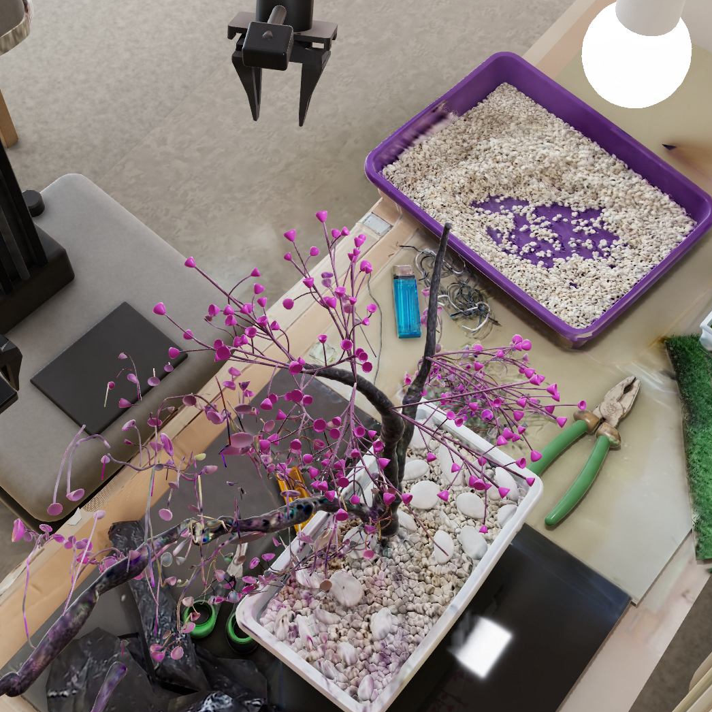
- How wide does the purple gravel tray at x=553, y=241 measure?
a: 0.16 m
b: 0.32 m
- b
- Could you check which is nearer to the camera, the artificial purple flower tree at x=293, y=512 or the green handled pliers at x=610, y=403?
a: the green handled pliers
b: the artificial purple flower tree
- b
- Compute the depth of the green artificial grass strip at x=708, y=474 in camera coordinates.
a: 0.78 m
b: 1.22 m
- b
